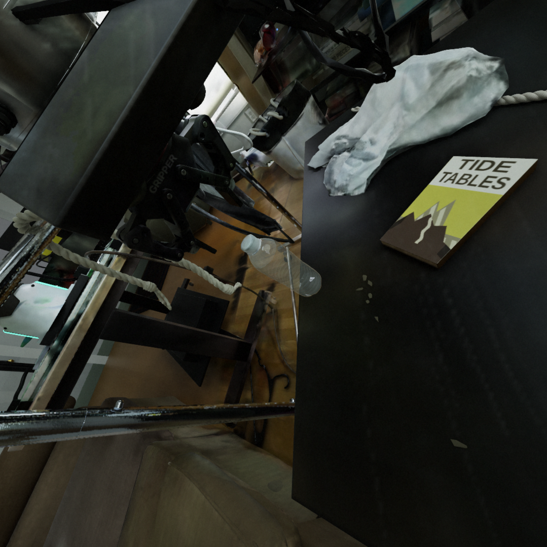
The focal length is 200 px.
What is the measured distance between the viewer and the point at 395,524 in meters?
0.25

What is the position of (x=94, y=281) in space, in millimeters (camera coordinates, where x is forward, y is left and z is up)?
(563, 568, -21)

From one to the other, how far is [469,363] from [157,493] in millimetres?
775

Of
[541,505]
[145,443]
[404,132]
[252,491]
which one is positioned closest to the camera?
[541,505]

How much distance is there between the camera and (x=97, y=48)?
0.07m

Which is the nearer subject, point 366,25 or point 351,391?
point 351,391

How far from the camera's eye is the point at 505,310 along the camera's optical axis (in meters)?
0.26

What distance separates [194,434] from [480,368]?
1.00 meters

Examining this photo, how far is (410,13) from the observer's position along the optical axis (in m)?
0.88

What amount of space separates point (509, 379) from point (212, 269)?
1063mm

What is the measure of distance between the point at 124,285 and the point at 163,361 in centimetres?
139.0

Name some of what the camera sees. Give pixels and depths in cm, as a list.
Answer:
- white rope (75, 259): 25.5 cm
- clear plastic water bottle (279, 261): 32.3 cm
- book (462, 198): 30.9 cm
- white cloth (409, 105): 38.6 cm

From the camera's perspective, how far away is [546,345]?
0.23 m

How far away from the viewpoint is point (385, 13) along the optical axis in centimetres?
99.4

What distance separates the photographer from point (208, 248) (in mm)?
236

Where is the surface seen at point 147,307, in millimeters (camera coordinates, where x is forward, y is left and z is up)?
(1574, 1086, -273)

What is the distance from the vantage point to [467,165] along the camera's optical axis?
0.32 meters

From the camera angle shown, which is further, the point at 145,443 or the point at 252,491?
the point at 145,443
